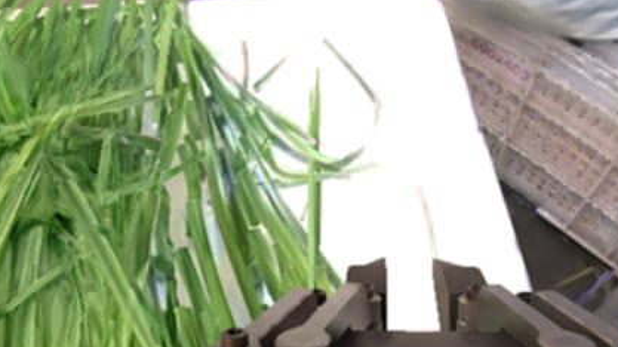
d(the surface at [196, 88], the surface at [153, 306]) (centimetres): 15
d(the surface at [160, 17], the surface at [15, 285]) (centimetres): 21
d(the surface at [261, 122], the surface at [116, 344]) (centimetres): 17
